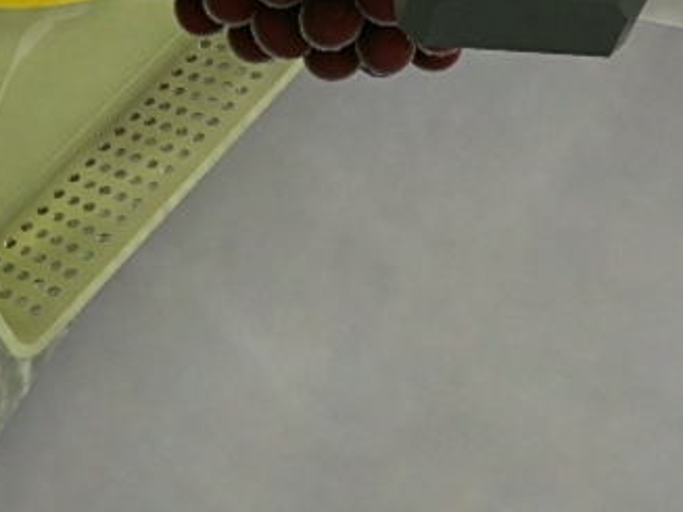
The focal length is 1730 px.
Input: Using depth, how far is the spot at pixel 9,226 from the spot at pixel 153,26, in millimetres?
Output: about 154 mm
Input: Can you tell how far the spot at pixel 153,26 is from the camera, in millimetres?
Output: about 1069 mm
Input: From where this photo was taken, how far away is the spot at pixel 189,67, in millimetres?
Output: about 1076 mm
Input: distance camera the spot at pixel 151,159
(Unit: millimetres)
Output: about 1027 mm
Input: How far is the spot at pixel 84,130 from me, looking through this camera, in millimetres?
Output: about 1048 mm
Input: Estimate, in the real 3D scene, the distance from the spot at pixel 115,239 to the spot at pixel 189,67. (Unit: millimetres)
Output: about 141 mm
